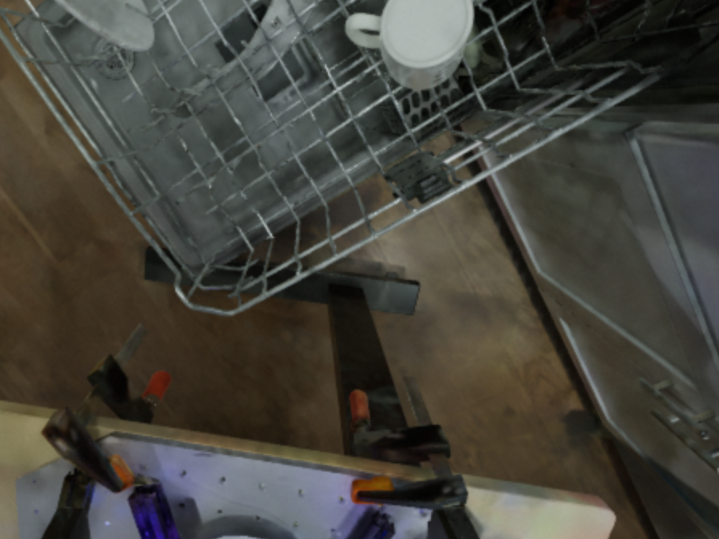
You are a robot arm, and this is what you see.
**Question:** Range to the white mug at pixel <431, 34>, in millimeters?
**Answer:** Around 502 mm.

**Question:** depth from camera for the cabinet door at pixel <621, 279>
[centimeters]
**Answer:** Estimated at 77.3 cm.

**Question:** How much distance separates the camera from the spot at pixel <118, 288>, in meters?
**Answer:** 1.245 m, roughly.

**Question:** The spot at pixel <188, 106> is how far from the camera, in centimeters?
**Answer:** That's 59.9 cm.

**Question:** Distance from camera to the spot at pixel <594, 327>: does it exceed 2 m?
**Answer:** No

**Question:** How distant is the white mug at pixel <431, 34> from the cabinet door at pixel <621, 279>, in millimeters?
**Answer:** Roughly 457 mm.

